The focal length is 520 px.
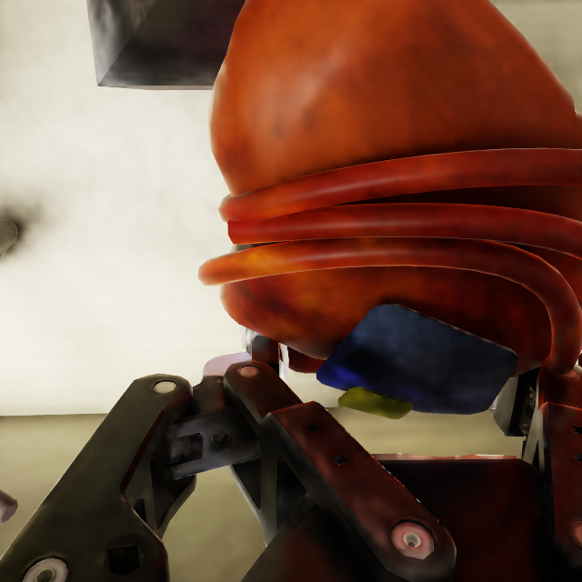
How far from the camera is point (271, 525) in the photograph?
0.343ft

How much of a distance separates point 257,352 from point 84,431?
139 millimetres

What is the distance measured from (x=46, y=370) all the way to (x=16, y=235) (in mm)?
64

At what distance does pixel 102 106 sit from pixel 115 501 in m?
0.16

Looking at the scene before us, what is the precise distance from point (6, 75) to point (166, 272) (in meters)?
0.09

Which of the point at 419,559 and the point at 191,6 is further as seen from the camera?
the point at 191,6

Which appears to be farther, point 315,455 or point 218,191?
point 218,191

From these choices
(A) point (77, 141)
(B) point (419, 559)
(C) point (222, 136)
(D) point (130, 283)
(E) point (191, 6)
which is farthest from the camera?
(D) point (130, 283)

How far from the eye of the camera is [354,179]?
8.2 centimetres

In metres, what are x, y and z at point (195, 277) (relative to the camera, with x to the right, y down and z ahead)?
(-0.041, -0.006, 0.225)

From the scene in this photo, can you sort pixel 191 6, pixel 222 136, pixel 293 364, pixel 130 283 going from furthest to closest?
1. pixel 130 283
2. pixel 293 364
3. pixel 191 6
4. pixel 222 136

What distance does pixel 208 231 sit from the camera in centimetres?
21.8

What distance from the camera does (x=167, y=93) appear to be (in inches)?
7.85

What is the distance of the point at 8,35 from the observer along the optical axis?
0.626 feet

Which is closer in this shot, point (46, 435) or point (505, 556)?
point (505, 556)

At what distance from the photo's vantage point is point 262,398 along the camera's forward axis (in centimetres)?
10.9

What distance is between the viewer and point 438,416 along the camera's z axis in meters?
0.24

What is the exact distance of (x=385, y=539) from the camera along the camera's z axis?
7.2 cm

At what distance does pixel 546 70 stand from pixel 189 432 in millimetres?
97

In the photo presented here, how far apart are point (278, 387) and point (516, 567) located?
55 mm

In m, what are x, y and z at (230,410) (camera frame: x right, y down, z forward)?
(-0.013, 0.026, 0.116)

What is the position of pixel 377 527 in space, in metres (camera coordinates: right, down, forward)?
(0.012, 0.033, 0.073)

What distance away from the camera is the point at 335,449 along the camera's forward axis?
8.9cm
